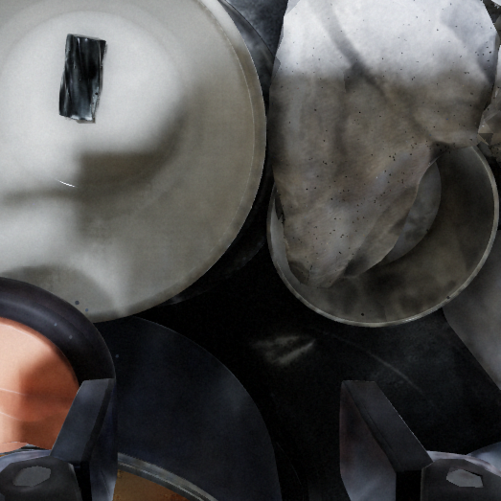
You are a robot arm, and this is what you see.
Operator: Compute the left/right, up/down and forward/back components of the move to the point at (292, 472), in the hand frame. (Unit: mm) Leave out the unit. Count right and down and forward as positive.
Robot: (52, 142, 233)
Operator: How far is the point at (223, 49) from me, looking through this camera in mm? Leave out the unit.
Robot: 247
Operator: On which side, left or right, of the fingers is the white towel at (366, 66)?
Robot: right
Operator: How far sideways must you move the gripper to be aligned with the point at (28, 101) in mm? Leave out the unit. Positive means right.
Robot: -90
Operator: What's the along-axis gap between the gripper tips and the white towel at (366, 66) in mm? Leave out the unit.
Robot: 137
